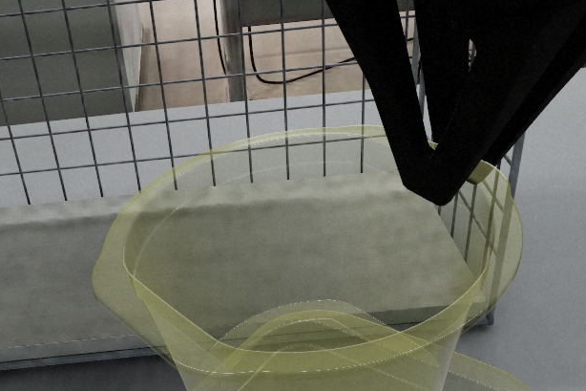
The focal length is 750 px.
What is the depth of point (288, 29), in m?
0.446
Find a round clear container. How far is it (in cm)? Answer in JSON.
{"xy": [250, 269], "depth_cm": 24.9}
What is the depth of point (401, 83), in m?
0.196
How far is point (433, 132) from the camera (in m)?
0.220
